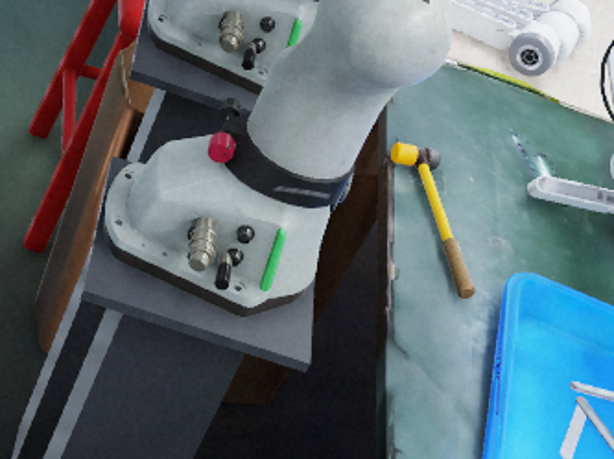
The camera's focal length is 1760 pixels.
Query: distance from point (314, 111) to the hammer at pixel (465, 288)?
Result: 0.35 meters
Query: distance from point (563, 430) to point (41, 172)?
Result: 1.50 meters
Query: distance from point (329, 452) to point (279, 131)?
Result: 1.22 meters
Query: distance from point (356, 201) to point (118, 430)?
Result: 0.80 meters
